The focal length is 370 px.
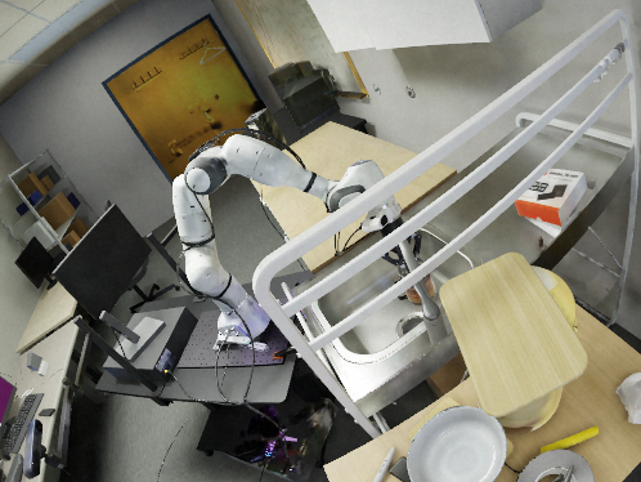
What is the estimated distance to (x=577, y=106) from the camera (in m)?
0.997

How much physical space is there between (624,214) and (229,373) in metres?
1.568

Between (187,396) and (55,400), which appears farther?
(55,400)

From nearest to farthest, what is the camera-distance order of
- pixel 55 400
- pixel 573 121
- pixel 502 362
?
pixel 502 362, pixel 573 121, pixel 55 400

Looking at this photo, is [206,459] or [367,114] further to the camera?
[367,114]

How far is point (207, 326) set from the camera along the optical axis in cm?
149.7

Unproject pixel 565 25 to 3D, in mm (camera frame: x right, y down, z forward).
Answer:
(785, -621, 824)

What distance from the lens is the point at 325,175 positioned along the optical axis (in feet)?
5.711

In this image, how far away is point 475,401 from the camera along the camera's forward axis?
66.7 centimetres

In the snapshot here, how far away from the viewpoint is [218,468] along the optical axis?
173.6 cm

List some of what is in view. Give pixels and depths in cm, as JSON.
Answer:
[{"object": "wooden board", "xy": [492, 318], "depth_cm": 48.0}, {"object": "bowl", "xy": [465, 465], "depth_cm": 55.3}, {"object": "grey ring", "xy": [578, 481], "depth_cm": 41.1}, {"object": "desktop monitor", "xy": [101, 281], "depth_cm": 135.5}]

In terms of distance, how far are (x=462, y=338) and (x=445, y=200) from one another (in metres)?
0.223

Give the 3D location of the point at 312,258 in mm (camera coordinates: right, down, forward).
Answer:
(-29, 61, 1292)

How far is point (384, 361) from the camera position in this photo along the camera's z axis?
0.856 m

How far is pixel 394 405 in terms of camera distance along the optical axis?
5.495 ft

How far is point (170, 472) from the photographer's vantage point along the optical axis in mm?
1797

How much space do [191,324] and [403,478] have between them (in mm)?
1200

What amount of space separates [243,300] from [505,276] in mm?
913
